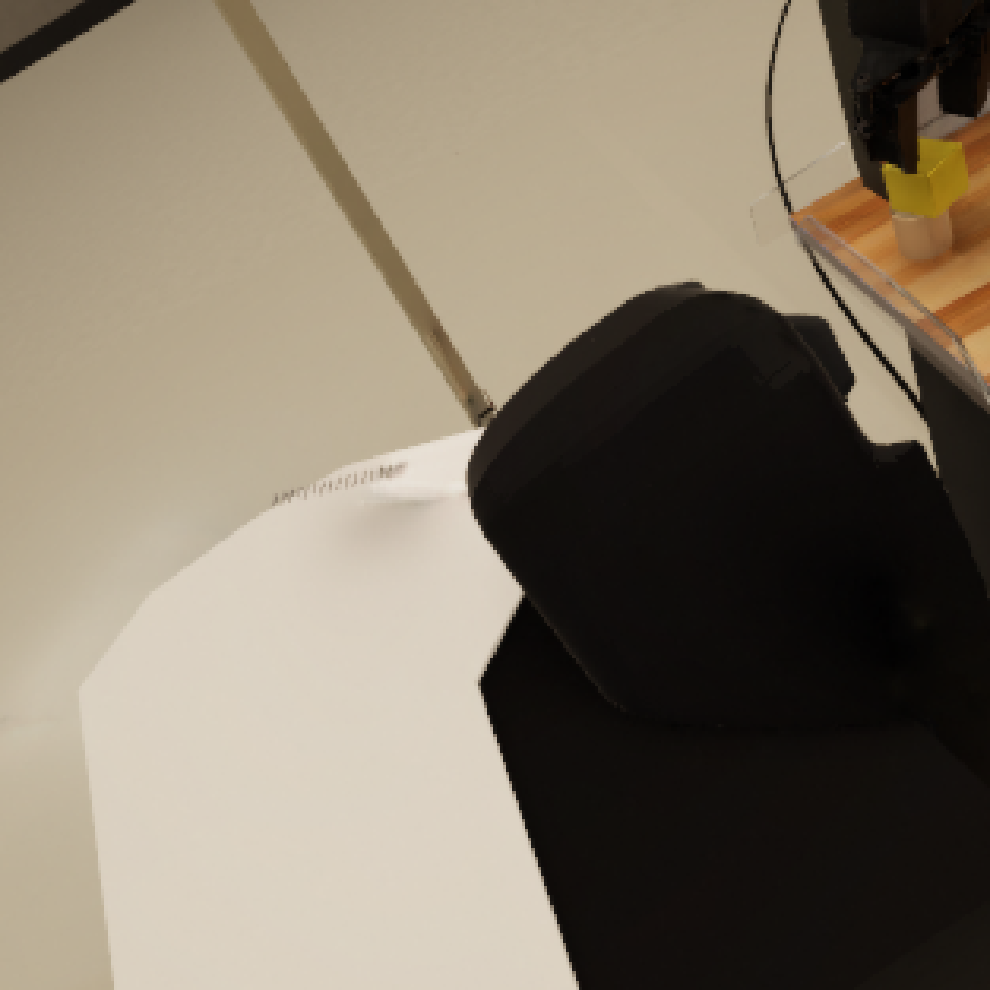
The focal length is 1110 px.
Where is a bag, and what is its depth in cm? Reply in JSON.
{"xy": [729, 485], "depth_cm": 47.4}
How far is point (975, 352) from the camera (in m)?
0.561
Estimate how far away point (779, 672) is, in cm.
50.4
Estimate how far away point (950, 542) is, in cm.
46.4
